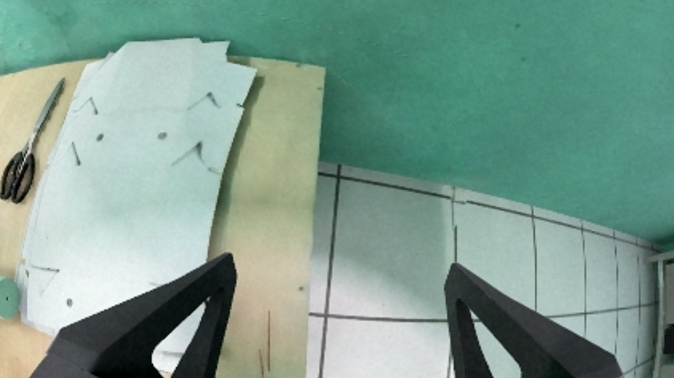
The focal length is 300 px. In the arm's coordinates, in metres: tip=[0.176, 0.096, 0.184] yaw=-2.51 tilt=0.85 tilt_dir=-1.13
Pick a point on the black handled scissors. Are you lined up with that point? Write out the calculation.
Black handled scissors: pixel (11, 184)
Where the gripper would land if lowered straight down: (301, 285)
Offset right in the picture ~ -0.402 m
Offset up in the picture ~ 0.071 m
Picture right, in the arm's axes = (cos(yaw), sin(yaw)) = (cos(-2.51), sin(-2.51)) = (-0.807, -0.590)
Picture up, in the arm's axes = (-sin(yaw), cos(yaw)) = (0.590, -0.807)
Move = offset right * picture right + offset up * picture up = -0.402 * (-0.807, -0.590) + 0.071 * (0.590, -0.807) = (0.366, 0.180) m
Target = tip + move = (0.176, 0.096) + (0.366, 0.180) = (0.542, 0.276) m
Distance to move = sqrt(0.366**2 + 0.180**2) = 0.408 m
Lined up (within 0.02 m)? 0.408 >= 0.02, so no
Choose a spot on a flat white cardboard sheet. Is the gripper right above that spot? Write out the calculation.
Flat white cardboard sheet: pixel (139, 208)
Where the gripper would land if lowered straight down: (301, 285)
Offset right in the picture ~ -0.170 m
Offset up in the picture ~ 0.056 m
Picture right, in the arm's axes = (cos(yaw), sin(yaw)) = (cos(-2.51), sin(-2.51)) = (-0.807, -0.590)
Picture up, in the arm's axes = (-sin(yaw), cos(yaw)) = (0.590, -0.807)
Move = offset right * picture right + offset up * picture up = -0.170 * (-0.807, -0.590) + 0.056 * (0.590, -0.807) = (0.170, 0.055) m
Target = tip + move = (0.176, 0.096) + (0.170, 0.055) = (0.346, 0.151) m
Distance to move = sqrt(0.170**2 + 0.055**2) = 0.179 m
Lined up (within 0.02 m)? 0.179 >= 0.02, so no
